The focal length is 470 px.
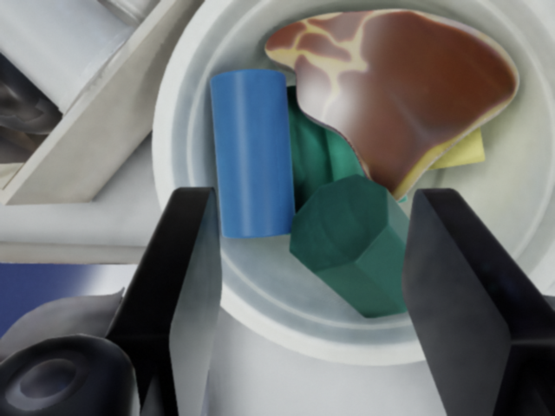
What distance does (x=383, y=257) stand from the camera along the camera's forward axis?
0.152 meters

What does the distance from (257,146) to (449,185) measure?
97 millimetres

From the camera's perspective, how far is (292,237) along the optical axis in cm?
17.0

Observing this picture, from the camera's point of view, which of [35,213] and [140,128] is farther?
[35,213]

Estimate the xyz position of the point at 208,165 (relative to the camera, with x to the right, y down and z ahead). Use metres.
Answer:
(-0.028, -0.018, 0.191)

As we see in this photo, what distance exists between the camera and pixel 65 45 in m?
0.167

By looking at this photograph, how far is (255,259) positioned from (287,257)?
0.068 feet

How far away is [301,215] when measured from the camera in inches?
6.83

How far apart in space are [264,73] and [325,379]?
0.147 meters

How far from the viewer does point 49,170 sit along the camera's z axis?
18.4 cm

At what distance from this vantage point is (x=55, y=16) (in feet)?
0.542

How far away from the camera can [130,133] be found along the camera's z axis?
0.217 metres

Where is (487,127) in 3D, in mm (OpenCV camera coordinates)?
(89, -34, 197)

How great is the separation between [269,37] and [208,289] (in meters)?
0.139

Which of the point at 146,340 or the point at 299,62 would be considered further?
the point at 299,62

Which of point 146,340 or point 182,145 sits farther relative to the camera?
point 182,145

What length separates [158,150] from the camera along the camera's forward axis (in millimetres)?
170
